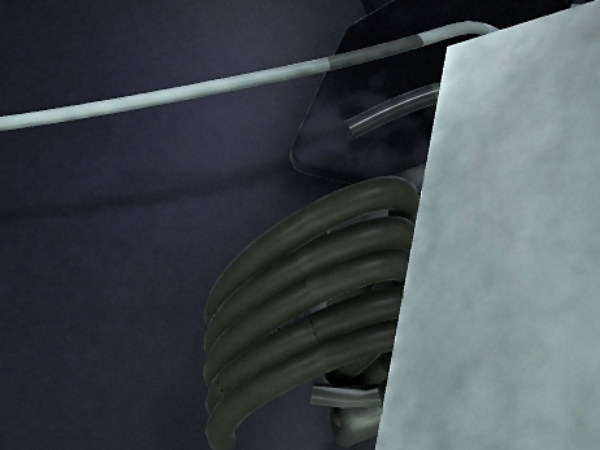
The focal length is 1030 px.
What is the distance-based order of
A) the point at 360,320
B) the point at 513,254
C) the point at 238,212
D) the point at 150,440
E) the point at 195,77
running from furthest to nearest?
the point at 195,77
the point at 238,212
the point at 150,440
the point at 360,320
the point at 513,254

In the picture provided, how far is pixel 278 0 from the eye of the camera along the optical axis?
0.49 metres

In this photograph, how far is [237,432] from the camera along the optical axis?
0.40 m

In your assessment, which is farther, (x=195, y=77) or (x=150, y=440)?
(x=195, y=77)

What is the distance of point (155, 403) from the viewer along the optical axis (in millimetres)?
404

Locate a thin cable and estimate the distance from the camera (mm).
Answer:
(135, 103), 379 mm

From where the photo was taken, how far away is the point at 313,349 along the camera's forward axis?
30.6 cm

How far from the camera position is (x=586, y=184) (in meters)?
0.14

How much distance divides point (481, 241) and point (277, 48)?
350mm

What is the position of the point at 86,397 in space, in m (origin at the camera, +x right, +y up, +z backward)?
(-0.085, -0.069, -0.403)

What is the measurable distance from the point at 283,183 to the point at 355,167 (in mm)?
38

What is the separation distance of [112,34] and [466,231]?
14.31 inches

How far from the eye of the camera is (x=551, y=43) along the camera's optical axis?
15.2 cm

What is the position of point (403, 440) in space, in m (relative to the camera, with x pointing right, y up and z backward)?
(0.014, -0.029, -0.140)

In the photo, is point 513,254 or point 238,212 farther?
point 238,212

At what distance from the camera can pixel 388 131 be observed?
43.6 cm

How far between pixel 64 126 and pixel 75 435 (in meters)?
0.14

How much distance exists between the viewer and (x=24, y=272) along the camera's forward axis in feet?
1.40
